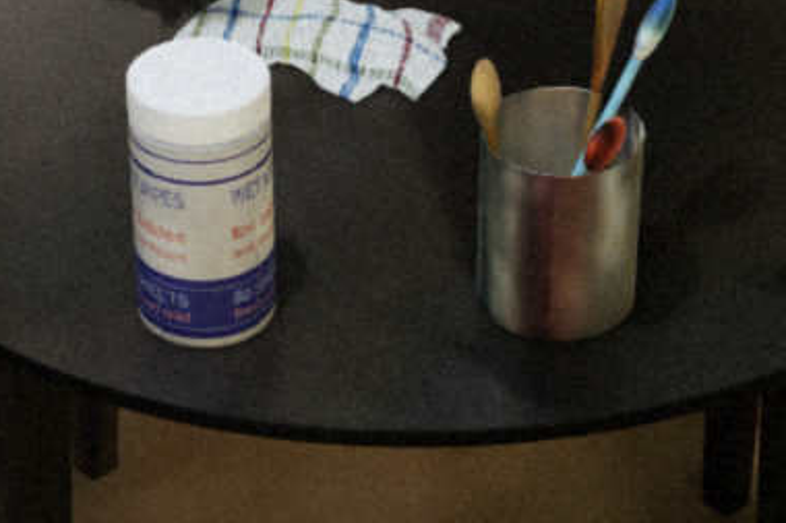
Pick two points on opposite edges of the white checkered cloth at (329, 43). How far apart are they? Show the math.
Actual span ≈ 22.7 cm
Edge pixels: (194, 17), (444, 66)
Span in the image = √((444 − 194)² + (66 − 17)²) = 255 px
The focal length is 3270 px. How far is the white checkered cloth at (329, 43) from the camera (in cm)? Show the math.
Distance = focal length × actual span ÷ span in the image = 3270 × 22.7 ÷ 255 = 291.1 cm
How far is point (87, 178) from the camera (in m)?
2.70
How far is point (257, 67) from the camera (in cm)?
243.4
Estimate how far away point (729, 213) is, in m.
2.62
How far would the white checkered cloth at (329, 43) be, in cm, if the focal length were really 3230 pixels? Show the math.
Distance = focal length × actual span ÷ span in the image = 3230 × 22.7 ÷ 255 = 287.5 cm
